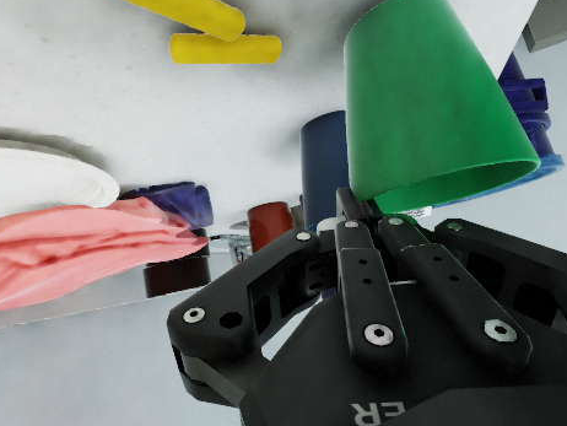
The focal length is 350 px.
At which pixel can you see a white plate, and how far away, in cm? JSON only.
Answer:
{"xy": [41, 170], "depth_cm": 25.5}

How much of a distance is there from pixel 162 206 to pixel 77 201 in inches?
3.67

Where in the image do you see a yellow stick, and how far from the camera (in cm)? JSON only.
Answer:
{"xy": [204, 17], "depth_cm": 13.9}

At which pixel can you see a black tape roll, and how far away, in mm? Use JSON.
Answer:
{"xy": [195, 270], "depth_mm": 575}

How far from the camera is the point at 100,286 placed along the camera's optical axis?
0.623m

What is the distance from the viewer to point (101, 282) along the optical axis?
2.059 ft

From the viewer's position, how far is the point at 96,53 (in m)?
0.158

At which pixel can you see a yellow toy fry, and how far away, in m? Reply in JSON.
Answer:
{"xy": [257, 52], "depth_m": 0.167}

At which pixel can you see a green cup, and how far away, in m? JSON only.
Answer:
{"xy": [435, 116], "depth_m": 0.130}

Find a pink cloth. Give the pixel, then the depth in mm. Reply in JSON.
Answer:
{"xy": [54, 240], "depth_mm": 312}

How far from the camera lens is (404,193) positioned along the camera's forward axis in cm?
19.8

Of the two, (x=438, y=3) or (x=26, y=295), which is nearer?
(x=438, y=3)

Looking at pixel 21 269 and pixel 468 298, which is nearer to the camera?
pixel 468 298

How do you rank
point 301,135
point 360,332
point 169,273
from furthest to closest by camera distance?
1. point 169,273
2. point 301,135
3. point 360,332

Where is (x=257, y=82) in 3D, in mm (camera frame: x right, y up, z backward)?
(-16, 78, -210)

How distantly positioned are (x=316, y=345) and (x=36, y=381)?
59.1cm

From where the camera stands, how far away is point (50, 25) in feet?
0.453

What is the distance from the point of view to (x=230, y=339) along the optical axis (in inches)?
3.21

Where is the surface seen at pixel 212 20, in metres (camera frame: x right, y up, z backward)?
(-0.028, 0.077, -0.141)

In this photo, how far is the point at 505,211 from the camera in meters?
1.583

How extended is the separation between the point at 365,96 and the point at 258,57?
5.7cm

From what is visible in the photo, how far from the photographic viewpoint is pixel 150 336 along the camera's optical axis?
0.717m

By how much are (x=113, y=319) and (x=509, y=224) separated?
1.629 meters
